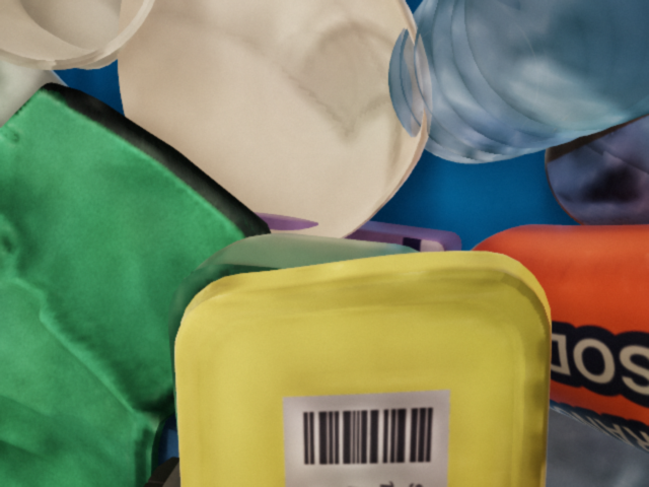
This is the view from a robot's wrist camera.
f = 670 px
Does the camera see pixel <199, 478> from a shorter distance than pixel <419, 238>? yes
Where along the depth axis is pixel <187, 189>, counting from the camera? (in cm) 22.0 centimetres
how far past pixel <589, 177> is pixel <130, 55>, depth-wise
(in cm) 6.0 centimetres
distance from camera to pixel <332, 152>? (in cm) 24.3 centimetres
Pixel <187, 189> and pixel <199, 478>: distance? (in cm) 10.8 centimetres
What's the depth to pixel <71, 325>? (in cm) 22.4 centimetres
